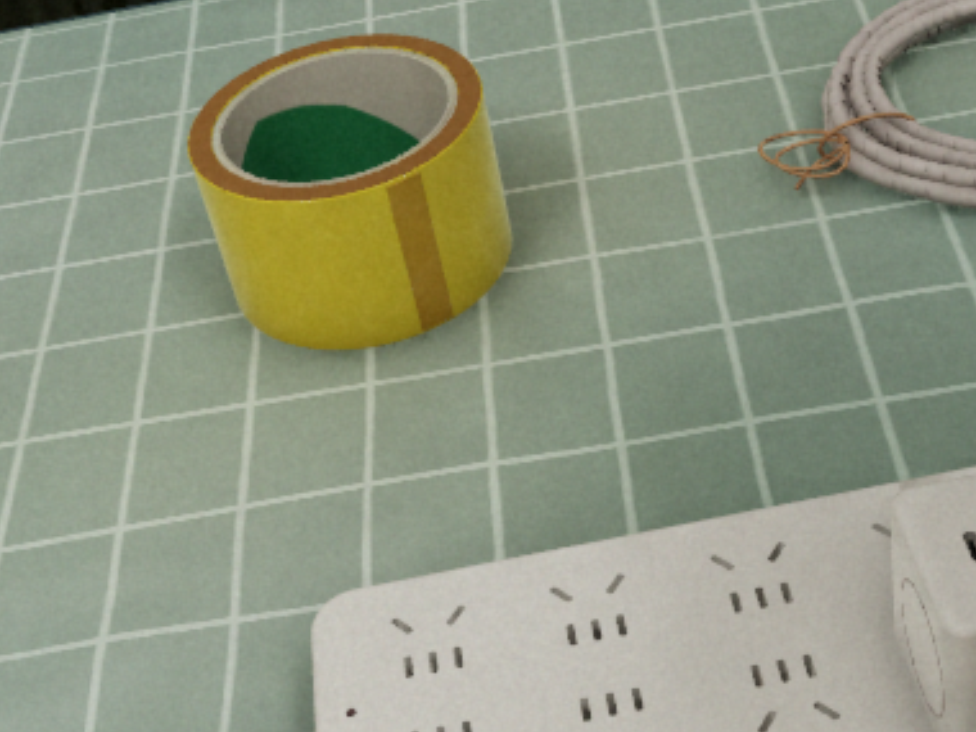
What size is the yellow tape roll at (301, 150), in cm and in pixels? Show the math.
True span: about 9.5 cm
Edges: (215, 238), (493, 146)
Apparent span = sqrt((493 - 215)^2 + (238 - 146)^2) = 293 px
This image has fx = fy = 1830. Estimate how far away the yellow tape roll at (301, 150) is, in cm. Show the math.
Distance = focal length * true span / apparent span = 1830 * 9.5 / 293 = 59.3 cm
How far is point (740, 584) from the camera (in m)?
0.464
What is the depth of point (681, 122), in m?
0.675
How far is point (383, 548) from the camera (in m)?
0.536
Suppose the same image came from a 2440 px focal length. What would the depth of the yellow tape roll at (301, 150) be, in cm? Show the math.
Distance = focal length * true span / apparent span = 2440 * 9.5 / 293 = 79.1 cm
